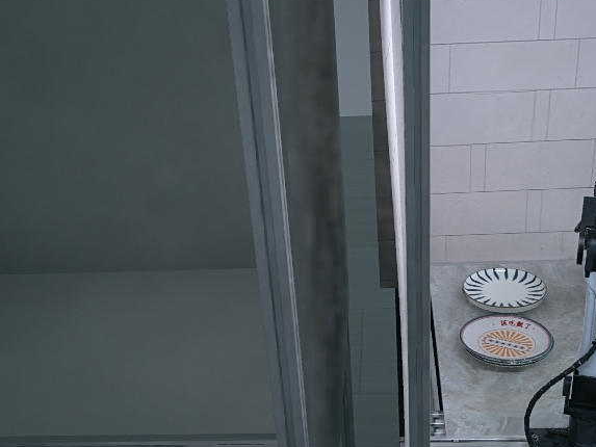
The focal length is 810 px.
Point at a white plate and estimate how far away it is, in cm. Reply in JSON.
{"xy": [508, 281], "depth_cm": 204.6}
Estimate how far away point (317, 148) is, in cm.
138.3
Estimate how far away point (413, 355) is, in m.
1.103
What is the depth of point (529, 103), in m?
1.997
